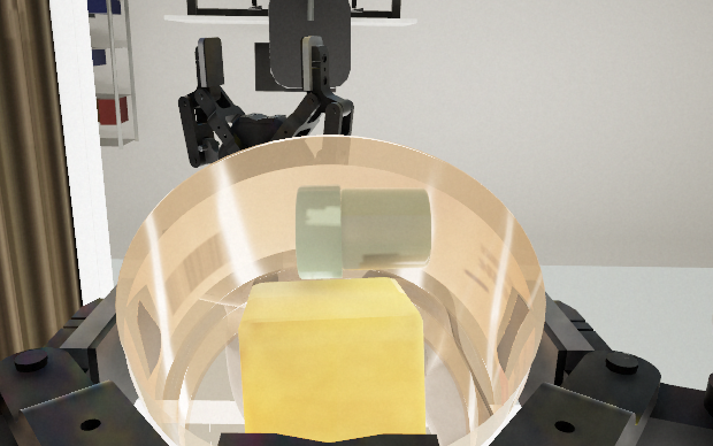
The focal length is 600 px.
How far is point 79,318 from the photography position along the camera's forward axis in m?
0.13

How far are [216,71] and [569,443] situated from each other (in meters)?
0.45

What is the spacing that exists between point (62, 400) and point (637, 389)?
8.6cm

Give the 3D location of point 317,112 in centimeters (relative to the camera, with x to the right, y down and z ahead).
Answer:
(-3.0, -8.5, 46.0)

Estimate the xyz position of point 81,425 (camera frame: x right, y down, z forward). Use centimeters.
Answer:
(-3.5, 2.6, 7.5)

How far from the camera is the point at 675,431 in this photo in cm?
9.8

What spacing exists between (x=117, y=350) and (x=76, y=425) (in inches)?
1.71

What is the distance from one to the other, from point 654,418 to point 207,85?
43.3cm

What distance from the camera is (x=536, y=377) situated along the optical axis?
122 millimetres

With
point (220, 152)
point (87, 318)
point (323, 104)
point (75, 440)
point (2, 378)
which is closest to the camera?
point (75, 440)

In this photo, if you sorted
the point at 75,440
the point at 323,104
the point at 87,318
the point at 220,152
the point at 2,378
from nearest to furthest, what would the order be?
the point at 75,440
the point at 2,378
the point at 87,318
the point at 323,104
the point at 220,152

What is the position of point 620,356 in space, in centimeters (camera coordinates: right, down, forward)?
(4.4, 2.2, 10.4)

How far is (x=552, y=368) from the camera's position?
4.46 inches

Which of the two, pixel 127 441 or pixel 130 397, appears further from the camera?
pixel 130 397

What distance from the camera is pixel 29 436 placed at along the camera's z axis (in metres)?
0.08

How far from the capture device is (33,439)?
7.4cm

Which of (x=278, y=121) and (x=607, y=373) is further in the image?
(x=278, y=121)

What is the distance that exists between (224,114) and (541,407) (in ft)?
1.41

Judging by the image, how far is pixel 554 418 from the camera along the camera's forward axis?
3.15 inches

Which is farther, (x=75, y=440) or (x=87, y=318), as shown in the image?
(x=87, y=318)

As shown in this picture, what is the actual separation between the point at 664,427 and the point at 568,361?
18 mm

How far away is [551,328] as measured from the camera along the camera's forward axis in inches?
4.68

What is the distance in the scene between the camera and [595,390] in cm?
9.6
